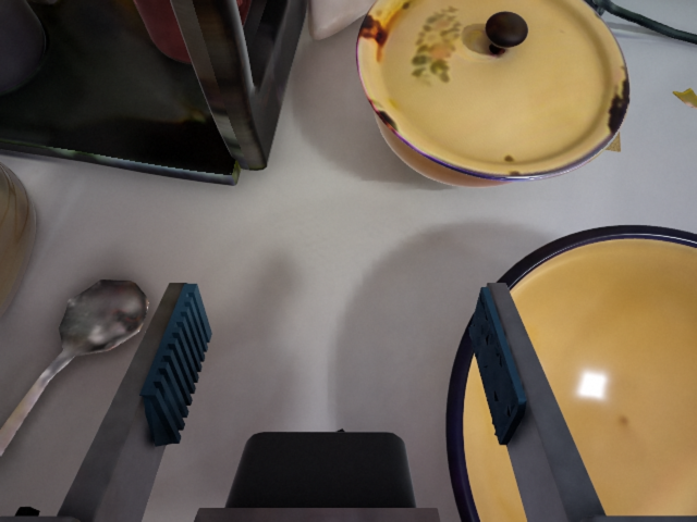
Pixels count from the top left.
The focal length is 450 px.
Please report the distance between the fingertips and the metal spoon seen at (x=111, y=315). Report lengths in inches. 7.2 inches
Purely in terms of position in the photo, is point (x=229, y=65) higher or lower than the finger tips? higher
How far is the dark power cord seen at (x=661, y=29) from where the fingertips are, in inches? 15.2 inches
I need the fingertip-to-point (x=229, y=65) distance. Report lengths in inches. 5.4 inches
